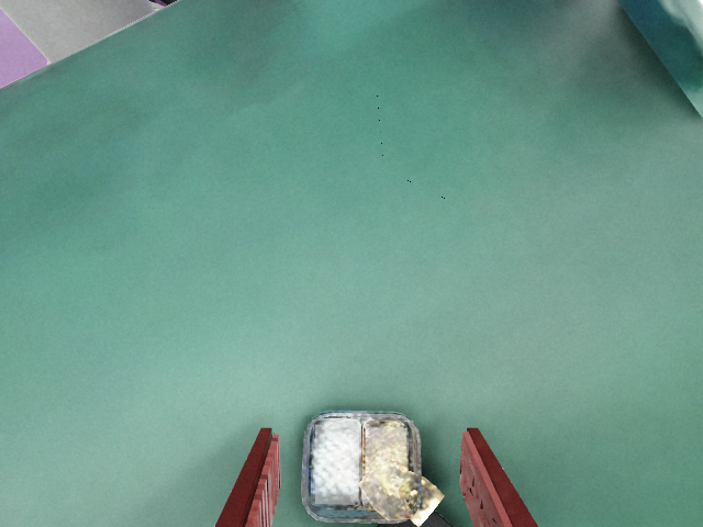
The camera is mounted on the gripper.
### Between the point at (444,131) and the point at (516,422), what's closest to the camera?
the point at (516,422)

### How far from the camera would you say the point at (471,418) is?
17.0 cm

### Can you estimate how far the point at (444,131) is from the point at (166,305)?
15.2 cm

